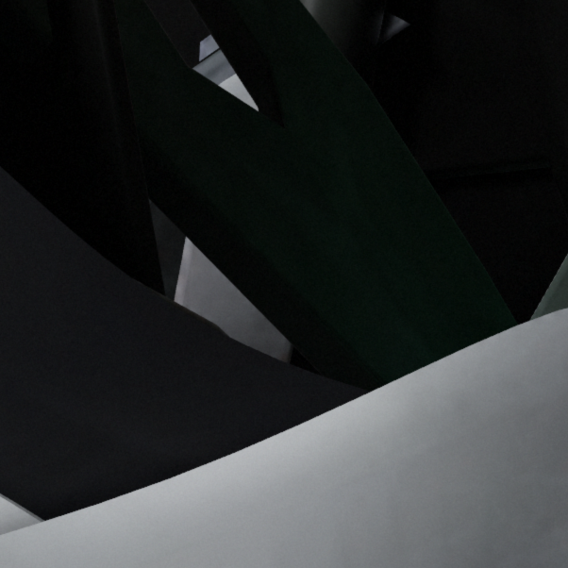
Input: Between pixel (122, 233) and pixel (22, 281), which is nearer the lens?
Output: I'd say pixel (22, 281).
Input: Which is nearer in depth, pixel (356, 433) or pixel (95, 191)?
Output: The nearer one is pixel (356, 433).
Input: Judging from the image, how far is pixel (281, 515) from pixel (356, 433)?
Output: Straight line: 1.1 cm.
Input: how far pixel (17, 200) from pixel (410, 447)
Output: I'd say 5.8 cm.
Input: How far is pixel (410, 447) from me, looking through this camera?
Output: Pixel (410, 447) sits about 28.3 cm away.
Input: Check: pixel (281, 515) nearer than 57 cm to camera? Reply YES or NO.
Output: YES
Input: Depth estimate for pixel (17, 200), please.
Output: Looks like 31.7 cm.
